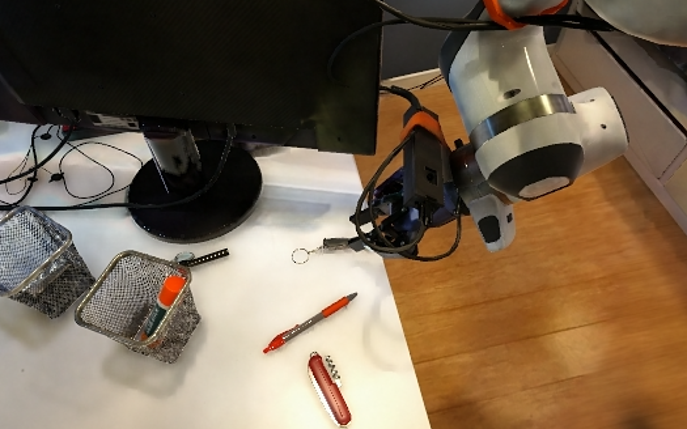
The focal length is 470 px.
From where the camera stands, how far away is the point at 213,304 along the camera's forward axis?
64.0cm

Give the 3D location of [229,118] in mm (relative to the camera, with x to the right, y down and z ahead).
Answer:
(-142, -120, 591)

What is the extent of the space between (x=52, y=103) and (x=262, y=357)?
424mm

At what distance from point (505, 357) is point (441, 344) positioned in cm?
18.6

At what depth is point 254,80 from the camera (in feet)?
1.76

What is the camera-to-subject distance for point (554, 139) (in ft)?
1.26

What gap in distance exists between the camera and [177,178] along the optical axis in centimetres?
67.8

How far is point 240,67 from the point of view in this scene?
20.66 inches

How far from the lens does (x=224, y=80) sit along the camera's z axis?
1.777 ft

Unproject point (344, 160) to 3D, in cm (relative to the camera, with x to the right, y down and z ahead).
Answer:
(0.3, -9.2, 79.1)

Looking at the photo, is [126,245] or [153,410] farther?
[126,245]

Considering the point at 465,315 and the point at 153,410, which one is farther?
the point at 465,315

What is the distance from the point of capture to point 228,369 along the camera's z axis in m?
0.59

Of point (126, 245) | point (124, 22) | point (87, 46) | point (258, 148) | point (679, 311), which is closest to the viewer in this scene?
point (124, 22)

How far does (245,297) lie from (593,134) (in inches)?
18.44

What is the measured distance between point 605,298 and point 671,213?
471mm

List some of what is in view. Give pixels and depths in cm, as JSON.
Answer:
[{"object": "mesh container", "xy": [59, 302], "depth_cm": 61.7}, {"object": "red pocket knife", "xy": [336, 404], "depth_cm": 54.4}]

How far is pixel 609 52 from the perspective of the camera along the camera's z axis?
5.805 ft
